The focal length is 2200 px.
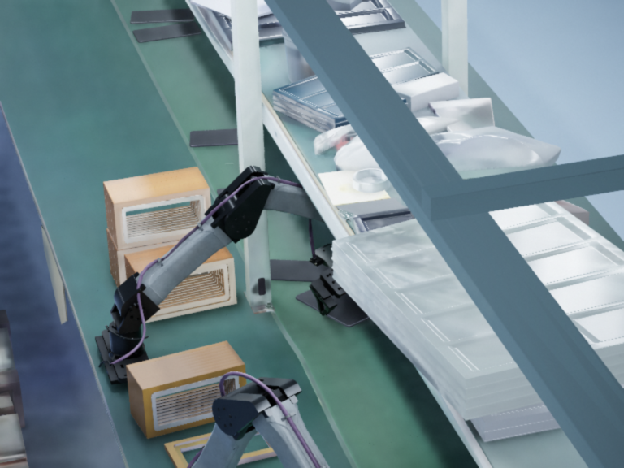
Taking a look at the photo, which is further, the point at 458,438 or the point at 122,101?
the point at 122,101

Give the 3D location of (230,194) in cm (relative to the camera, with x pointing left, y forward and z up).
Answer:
(15.8, 424.7, 7.6)

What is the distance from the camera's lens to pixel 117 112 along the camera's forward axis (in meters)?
5.416

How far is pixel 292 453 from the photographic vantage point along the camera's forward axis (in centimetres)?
339.1

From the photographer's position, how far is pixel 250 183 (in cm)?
422.5

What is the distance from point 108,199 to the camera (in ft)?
14.905

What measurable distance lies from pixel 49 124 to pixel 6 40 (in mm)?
585

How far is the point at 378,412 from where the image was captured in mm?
4138

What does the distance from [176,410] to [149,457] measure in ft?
0.434

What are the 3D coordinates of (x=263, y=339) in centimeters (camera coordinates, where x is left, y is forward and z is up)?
(9.7, 439.5, -21.0)

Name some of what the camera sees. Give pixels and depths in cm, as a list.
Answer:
- pale upright post [243, 49]: 425.8 cm
- dark grey panel [162, 14]: 597.9 cm
- pale sheet [339, 183]: 394.8 cm

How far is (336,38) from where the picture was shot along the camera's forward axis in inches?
100.30

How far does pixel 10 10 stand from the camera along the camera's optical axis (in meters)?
6.059

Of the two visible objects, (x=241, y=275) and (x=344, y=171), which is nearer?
(x=344, y=171)

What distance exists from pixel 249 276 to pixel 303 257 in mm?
254

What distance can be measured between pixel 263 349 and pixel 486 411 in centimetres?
122.5

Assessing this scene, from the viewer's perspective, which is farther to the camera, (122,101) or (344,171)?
(122,101)

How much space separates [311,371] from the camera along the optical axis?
14.045 feet
